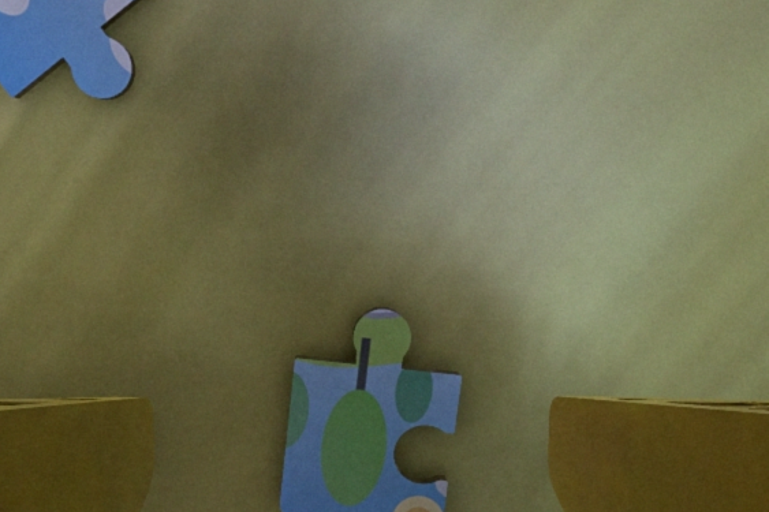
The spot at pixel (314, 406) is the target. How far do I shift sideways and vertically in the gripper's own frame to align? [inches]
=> 0.3 in to the left, 0.6 in down
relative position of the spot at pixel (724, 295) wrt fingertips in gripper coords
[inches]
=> 3.7 in to the right, 0.5 in up, 1.8 in forward
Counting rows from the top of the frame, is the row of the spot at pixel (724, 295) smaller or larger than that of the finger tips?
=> smaller
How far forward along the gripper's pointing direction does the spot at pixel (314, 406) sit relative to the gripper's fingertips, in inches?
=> ~1.6 in
